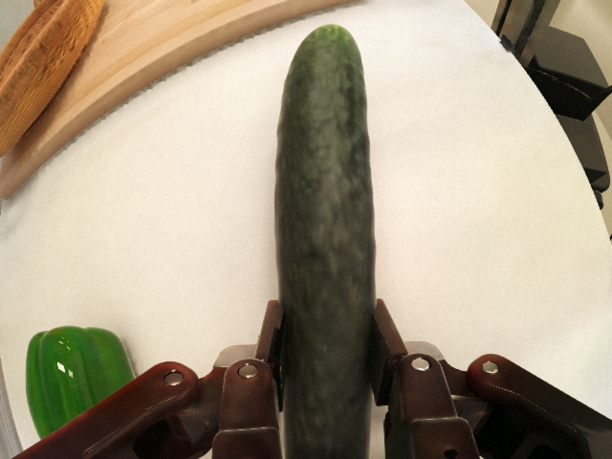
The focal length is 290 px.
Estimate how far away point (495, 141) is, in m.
0.143
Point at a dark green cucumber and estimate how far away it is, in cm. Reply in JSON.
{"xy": [337, 289], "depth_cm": 9.1}
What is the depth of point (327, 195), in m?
0.095
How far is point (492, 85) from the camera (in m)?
0.151
